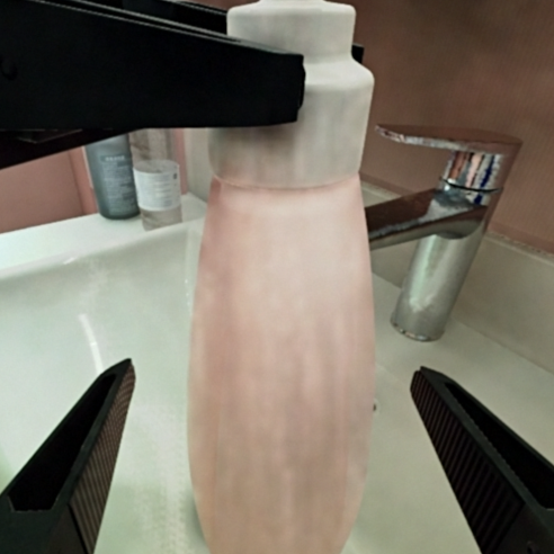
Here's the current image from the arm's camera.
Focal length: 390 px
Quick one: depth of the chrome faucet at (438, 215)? Approximately 9.9 in.
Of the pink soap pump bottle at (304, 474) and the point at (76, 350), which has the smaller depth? The pink soap pump bottle at (304, 474) sits closer.
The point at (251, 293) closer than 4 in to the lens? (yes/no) Yes
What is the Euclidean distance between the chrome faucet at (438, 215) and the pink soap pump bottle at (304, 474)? About 8.1 in apart.
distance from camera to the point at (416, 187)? Roughly 15.6 in.
